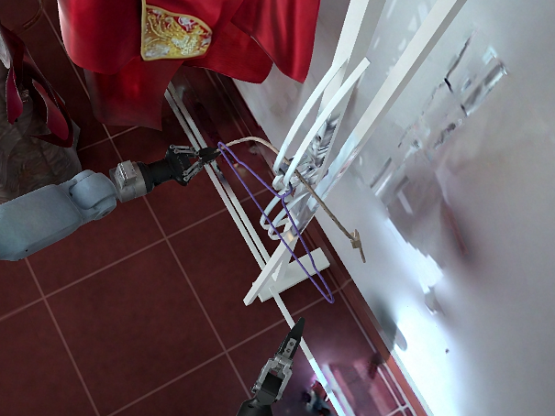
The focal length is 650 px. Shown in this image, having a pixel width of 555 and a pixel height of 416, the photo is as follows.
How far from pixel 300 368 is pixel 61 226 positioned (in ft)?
3.20

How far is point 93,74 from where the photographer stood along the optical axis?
1.61 m

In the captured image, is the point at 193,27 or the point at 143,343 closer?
the point at 193,27

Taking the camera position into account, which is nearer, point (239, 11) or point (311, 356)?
point (239, 11)

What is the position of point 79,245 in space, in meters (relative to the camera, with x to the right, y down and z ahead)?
(-0.611, 0.114, 2.009)

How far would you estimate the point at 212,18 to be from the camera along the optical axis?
4.260ft

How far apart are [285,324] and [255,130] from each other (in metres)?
0.63

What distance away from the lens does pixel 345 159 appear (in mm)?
1033

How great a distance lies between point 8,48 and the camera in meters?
1.51

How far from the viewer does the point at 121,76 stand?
1.63 m

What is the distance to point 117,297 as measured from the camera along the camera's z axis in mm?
1968

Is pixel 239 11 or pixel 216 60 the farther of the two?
pixel 216 60

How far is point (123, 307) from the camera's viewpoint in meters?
1.96

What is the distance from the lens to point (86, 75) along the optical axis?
1712 mm

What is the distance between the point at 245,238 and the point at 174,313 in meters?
0.32

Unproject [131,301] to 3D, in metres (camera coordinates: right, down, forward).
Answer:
(-0.440, 0.284, 1.968)

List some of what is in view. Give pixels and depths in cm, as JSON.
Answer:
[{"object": "white clothes rack", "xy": [302, 202], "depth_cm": 132.5}, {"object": "dark red cloth", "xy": [56, 120], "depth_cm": 163.0}, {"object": "thin cable", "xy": [356, 235], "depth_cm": 119.5}]

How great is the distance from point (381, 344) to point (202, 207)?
70.3 cm
